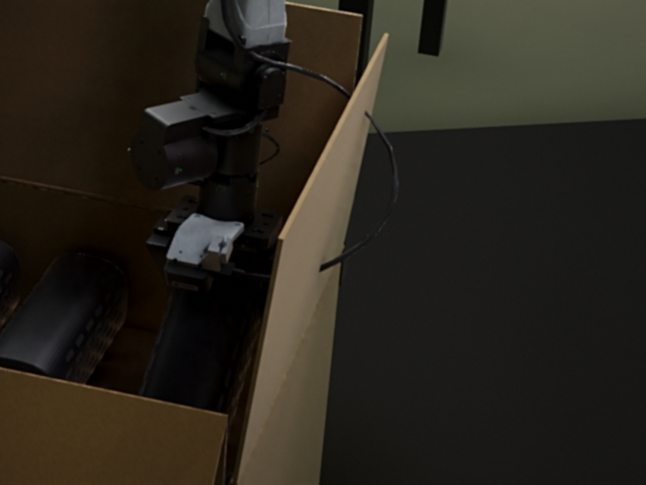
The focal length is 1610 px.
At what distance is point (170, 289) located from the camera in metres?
1.59

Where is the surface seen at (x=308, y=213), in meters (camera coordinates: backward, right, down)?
(-1.291, -0.012, -0.023)

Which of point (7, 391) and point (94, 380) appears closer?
point (7, 391)

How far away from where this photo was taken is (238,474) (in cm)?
130.9

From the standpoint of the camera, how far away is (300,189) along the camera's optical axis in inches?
64.49

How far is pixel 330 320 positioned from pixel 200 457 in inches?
16.81

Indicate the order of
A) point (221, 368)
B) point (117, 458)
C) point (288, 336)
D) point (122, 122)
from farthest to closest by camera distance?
point (122, 122) → point (221, 368) → point (288, 336) → point (117, 458)

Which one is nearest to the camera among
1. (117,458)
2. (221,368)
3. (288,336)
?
(117,458)

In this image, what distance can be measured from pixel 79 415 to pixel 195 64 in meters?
0.37

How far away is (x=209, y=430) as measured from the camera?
50.03 inches

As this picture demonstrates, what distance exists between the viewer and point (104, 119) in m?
1.66

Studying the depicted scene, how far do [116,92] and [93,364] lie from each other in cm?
27.8

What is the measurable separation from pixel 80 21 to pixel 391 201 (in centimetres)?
37.9

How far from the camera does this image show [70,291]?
1642 mm

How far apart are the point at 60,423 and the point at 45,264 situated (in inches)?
19.19

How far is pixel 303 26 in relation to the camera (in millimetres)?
1567

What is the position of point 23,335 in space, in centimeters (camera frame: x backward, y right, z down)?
(-157.0, -29.2, 9.0)

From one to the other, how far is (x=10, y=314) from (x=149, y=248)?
0.28 metres

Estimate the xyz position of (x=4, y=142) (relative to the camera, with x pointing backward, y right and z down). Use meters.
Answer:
(-1.693, -0.334, -0.105)

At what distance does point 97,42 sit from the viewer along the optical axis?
1622 millimetres

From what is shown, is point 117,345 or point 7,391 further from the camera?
point 117,345

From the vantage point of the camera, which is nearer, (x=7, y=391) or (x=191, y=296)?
(x=7, y=391)

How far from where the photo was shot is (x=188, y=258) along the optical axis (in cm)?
148.6
